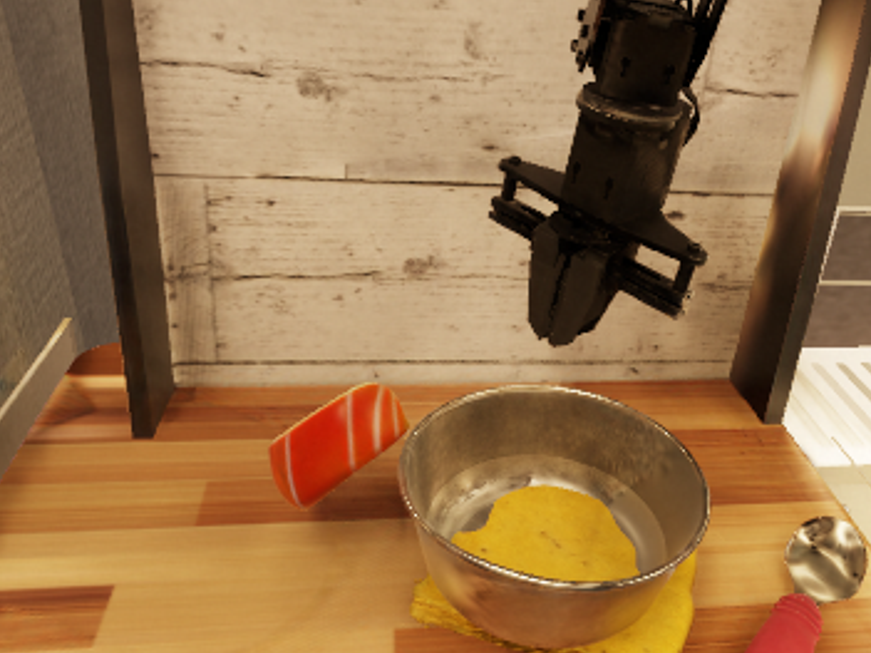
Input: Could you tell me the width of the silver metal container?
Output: about 0.116 meters
